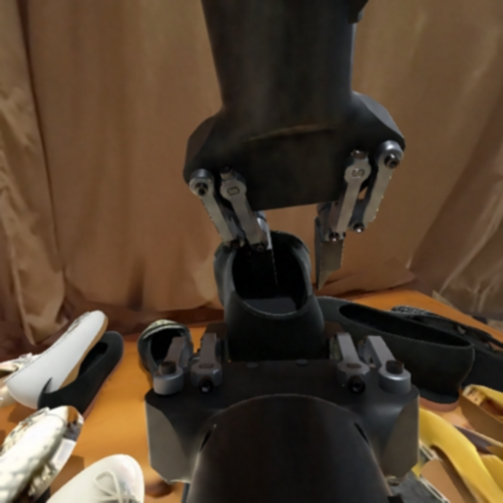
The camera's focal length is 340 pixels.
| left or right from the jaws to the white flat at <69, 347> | left |
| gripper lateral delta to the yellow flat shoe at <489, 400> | right 24 cm |
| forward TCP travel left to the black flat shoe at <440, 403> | 18 cm |
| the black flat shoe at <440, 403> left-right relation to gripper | right |
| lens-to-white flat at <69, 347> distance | 51 cm |
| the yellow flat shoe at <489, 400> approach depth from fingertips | 14 cm |
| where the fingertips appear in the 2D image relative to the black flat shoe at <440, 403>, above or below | above |
